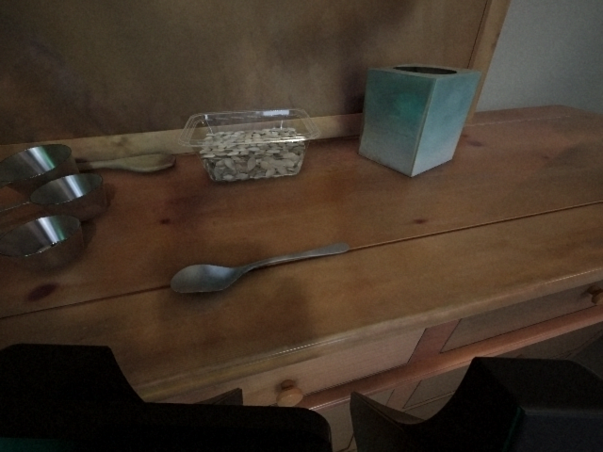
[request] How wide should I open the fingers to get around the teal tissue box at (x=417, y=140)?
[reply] 0.155 metres
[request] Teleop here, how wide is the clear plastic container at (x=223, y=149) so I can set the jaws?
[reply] 0.156 metres
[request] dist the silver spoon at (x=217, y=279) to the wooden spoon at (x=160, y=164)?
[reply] 0.287 metres
